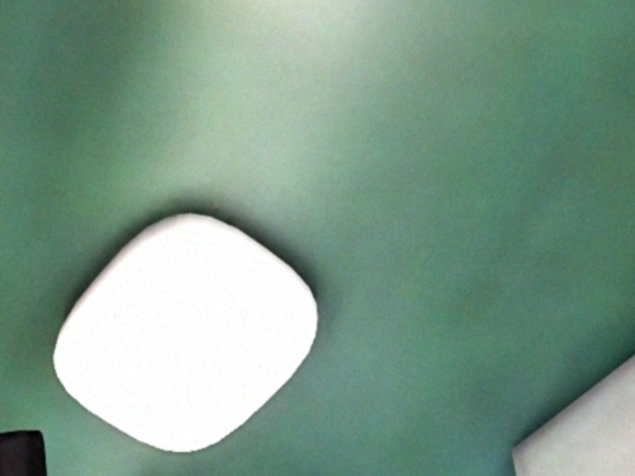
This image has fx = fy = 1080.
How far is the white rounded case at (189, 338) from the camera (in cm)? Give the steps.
True span ≈ 6.6 cm
Edges: (103, 269), (267, 400)
Apparent span = √((267 - 103)² + (400 - 269)²) = 210 px
Distance = focal length · true span / apparent span = 1080 · 6.6 / 210 = 33.9 cm
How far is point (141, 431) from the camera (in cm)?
34.8
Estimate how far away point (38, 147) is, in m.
0.317
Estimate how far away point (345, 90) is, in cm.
30.6
